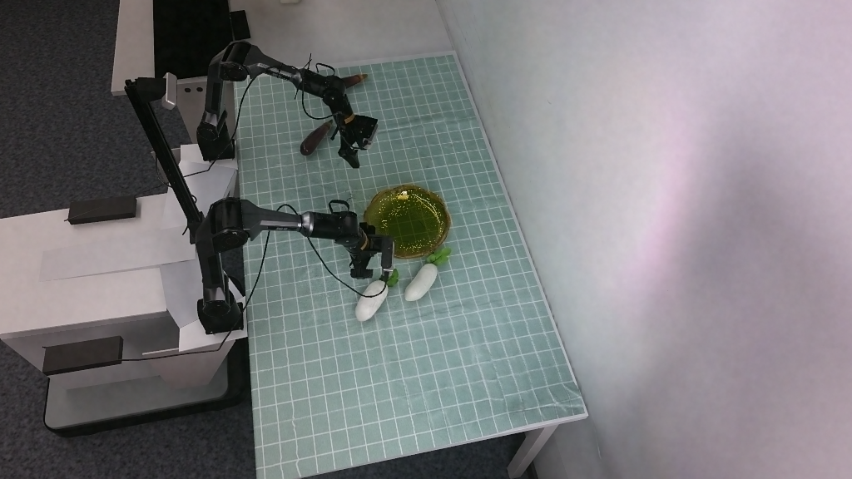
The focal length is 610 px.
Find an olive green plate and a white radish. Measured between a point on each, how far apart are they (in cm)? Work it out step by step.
Olive green plate: at (407, 205), depth ≈ 180.3 cm
White radish: at (413, 288), depth ≈ 161.3 cm
Difference across the image ≈ 23.0 cm
Depth difference = 180.3 − 161.3 = 19.0 cm
Straight-line distance = √(difference across the image² + depth difference²) = √(23.0² + 19.0²) = 29.8 cm
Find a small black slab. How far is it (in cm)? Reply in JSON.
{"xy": [239, 27], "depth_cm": 228.9}
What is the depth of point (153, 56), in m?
2.190
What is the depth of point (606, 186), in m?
1.229
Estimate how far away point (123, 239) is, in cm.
176.6
